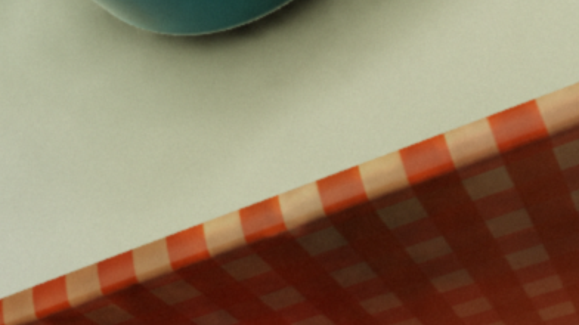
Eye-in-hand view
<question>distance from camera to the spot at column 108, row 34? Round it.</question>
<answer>About 26 centimetres</answer>
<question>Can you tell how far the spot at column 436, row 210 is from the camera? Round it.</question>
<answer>About 10 centimetres</answer>
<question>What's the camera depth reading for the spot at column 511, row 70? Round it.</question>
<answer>About 20 centimetres</answer>
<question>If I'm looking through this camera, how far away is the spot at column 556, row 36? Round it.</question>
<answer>About 20 centimetres</answer>
